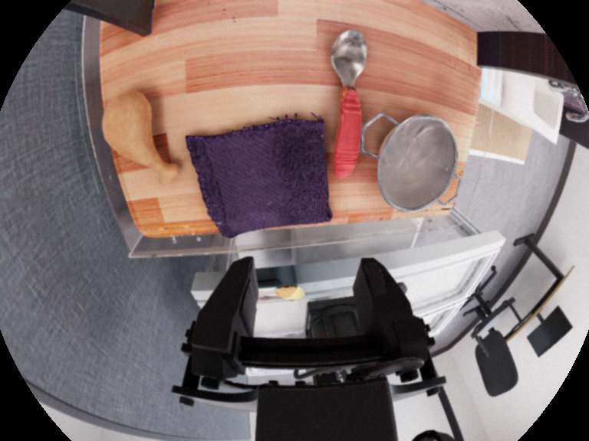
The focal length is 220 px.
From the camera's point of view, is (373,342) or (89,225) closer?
(373,342)

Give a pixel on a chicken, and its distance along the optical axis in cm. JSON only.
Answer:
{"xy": [136, 143], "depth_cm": 12.5}

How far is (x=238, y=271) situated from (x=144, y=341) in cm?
30.4

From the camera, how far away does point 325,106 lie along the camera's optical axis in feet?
0.53

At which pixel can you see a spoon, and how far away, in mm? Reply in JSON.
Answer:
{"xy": [350, 59], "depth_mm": 137}

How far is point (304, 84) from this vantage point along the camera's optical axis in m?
0.15

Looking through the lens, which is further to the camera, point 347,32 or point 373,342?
point 347,32

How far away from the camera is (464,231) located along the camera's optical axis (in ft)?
1.51

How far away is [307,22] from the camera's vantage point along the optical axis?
0.12m

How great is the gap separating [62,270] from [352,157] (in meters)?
0.30

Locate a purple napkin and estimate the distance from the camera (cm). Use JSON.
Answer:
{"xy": [243, 181], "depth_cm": 17.7}

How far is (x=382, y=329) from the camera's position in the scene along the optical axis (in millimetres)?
67

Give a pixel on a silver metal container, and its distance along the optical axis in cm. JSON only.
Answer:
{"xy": [432, 151], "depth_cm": 18.5}

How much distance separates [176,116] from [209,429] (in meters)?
0.66

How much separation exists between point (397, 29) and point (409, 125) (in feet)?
0.30

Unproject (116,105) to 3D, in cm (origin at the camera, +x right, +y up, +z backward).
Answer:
(-12.9, 8.4, -10.4)

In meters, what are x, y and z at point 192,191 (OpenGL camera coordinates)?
(-0.095, 0.027, -0.185)

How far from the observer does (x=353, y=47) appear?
129 mm

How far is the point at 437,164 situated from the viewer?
0.19m

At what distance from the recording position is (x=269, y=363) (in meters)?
0.07

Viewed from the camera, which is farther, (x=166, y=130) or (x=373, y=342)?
(x=166, y=130)
